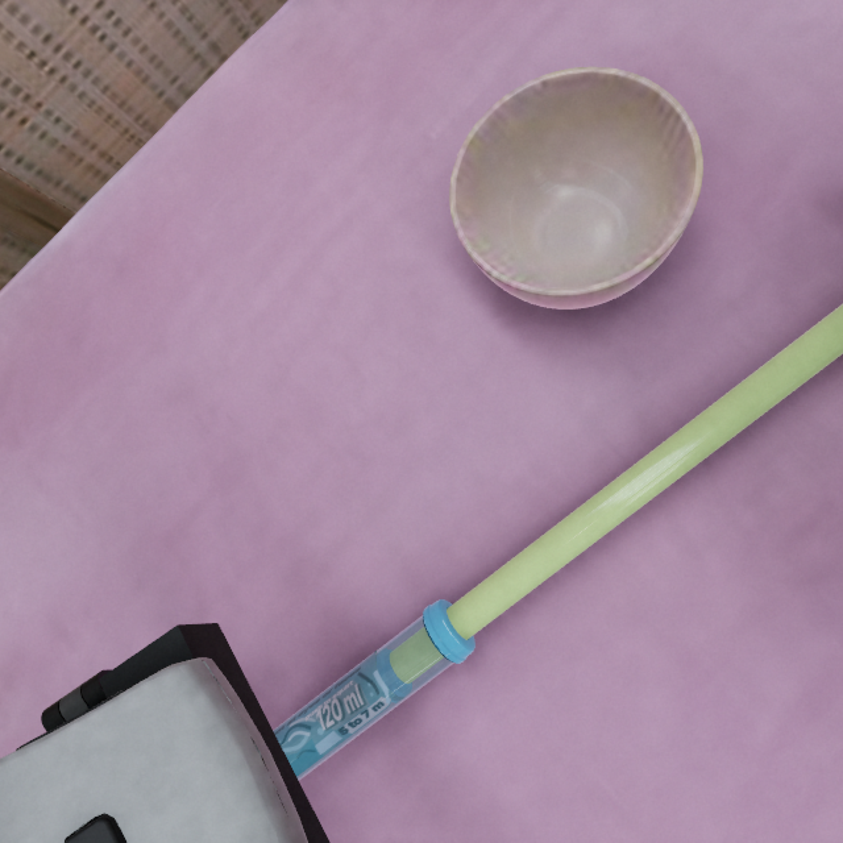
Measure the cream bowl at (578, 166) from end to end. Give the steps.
Real span ≈ 12.1 cm
Endpoints: (486, 275), (669, 92)
Span in the image = √((669 − 486)² + (275 − 92)²) = 259 px
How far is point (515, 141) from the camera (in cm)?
29.6
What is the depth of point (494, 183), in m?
0.304
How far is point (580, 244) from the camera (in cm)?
30.7
